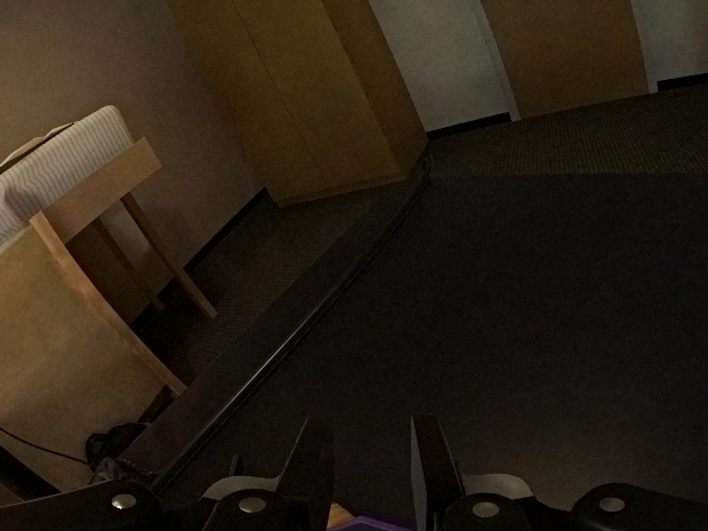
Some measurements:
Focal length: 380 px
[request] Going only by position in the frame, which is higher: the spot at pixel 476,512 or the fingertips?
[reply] the fingertips
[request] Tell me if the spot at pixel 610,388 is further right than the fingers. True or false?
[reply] true
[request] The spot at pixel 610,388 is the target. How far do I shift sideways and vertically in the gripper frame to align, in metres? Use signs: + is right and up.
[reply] 0.144, -0.037
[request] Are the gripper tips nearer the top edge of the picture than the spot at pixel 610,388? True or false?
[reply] false
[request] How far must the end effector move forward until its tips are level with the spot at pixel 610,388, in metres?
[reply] 0.108
